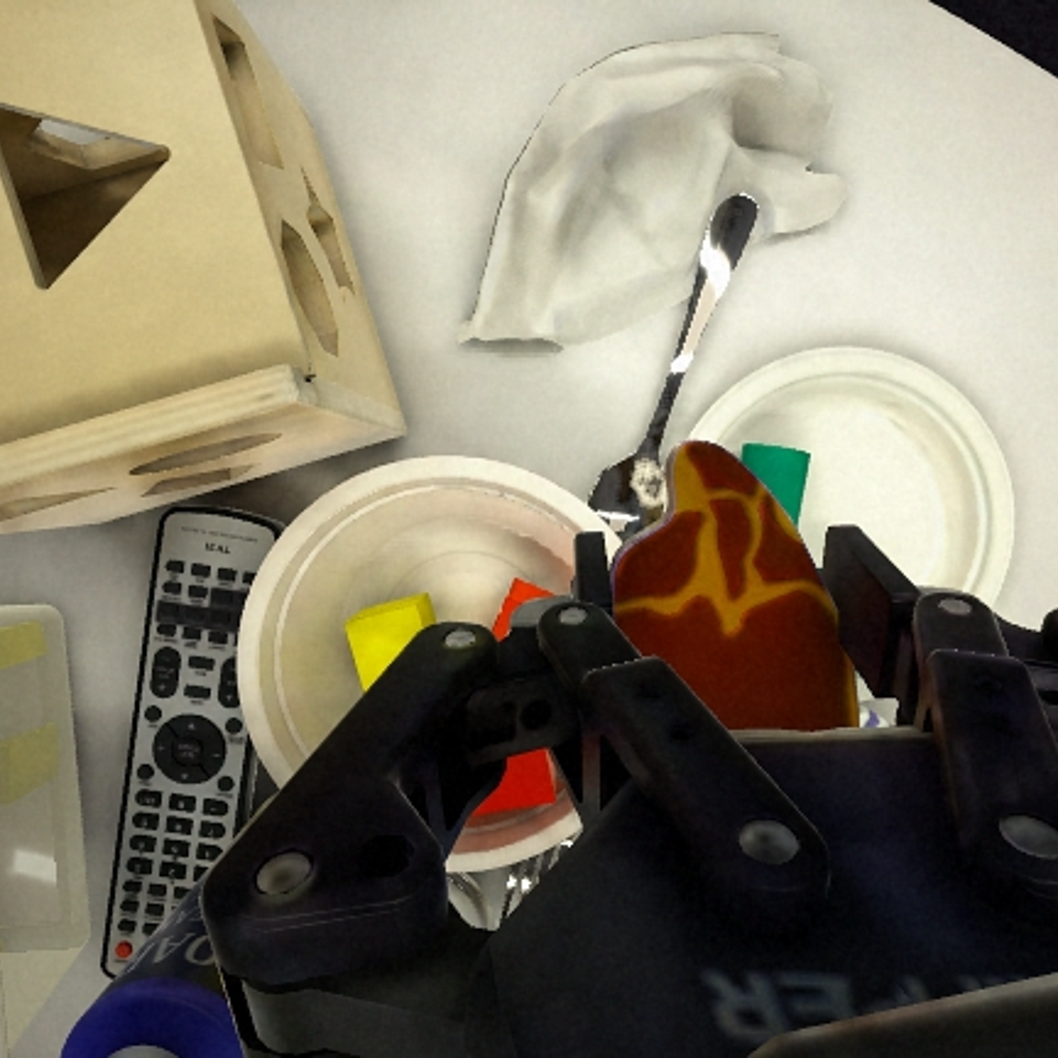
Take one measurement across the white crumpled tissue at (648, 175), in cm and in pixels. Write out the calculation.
Physical span ≈ 15.1 cm
Endpoints: (484, 266), (824, 78)
Span in the image = √((824 - 484)² + (266 - 78)²) = 389 px
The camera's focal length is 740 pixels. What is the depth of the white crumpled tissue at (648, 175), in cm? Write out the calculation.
Depth = focal length × physical span / span in the image = 740 × 15.1 / 389 = 28.7 cm
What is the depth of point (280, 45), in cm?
30.9
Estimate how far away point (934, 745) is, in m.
0.09
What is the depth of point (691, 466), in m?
0.16
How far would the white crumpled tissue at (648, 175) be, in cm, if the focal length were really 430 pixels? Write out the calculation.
Depth = focal length × physical span / span in the image = 430 × 15.1 / 389 = 16.7 cm
